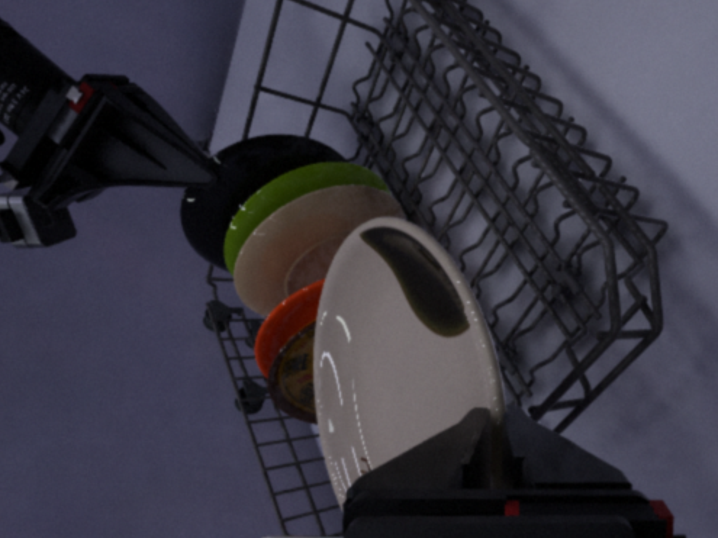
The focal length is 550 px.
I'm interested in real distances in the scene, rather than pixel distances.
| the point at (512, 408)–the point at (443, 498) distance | 7.9 cm |
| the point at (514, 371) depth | 38.0 cm |
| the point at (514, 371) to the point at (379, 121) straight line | 27.7 cm |
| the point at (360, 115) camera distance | 58.1 cm |
